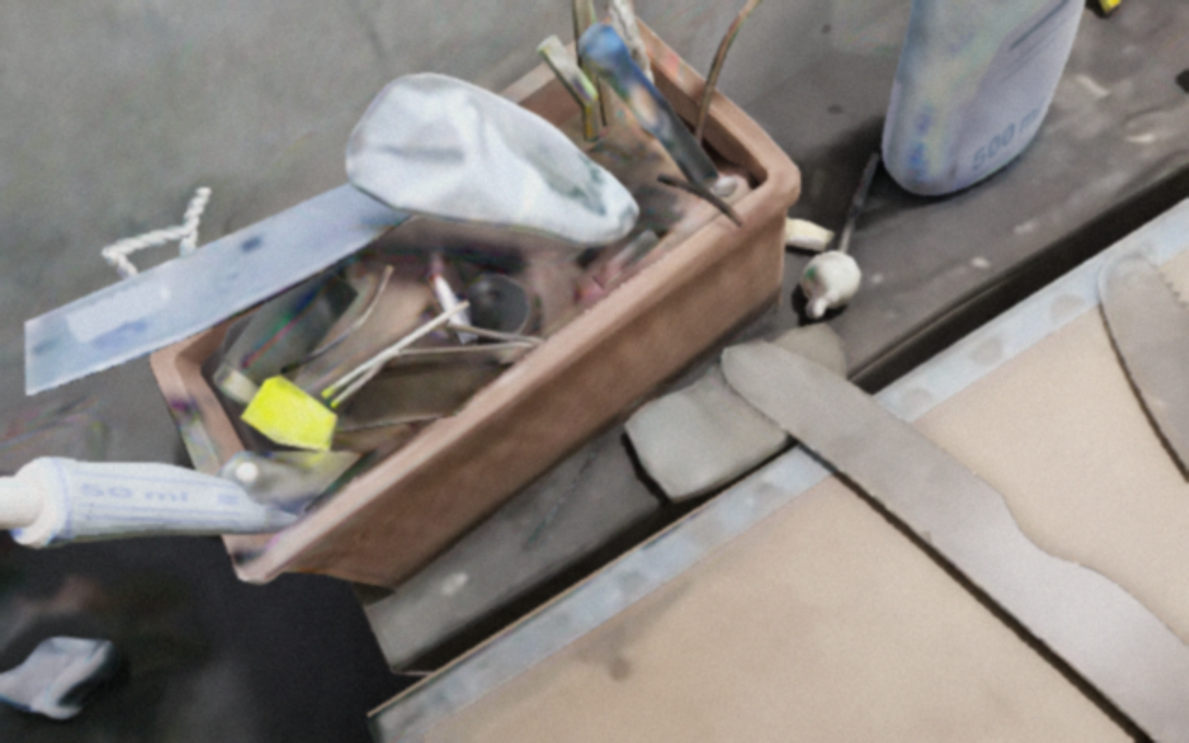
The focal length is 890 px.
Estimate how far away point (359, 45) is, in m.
0.344
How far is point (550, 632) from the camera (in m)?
0.409
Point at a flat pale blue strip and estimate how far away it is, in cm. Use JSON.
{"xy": [129, 327], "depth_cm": 30.3}
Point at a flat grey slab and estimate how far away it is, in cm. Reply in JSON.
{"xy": [688, 428], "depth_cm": 42.5}
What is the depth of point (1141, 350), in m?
0.390
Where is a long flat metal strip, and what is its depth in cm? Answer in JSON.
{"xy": [920, 493], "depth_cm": 38.6}
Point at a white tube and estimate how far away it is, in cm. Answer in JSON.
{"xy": [142, 496], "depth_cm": 28.9}
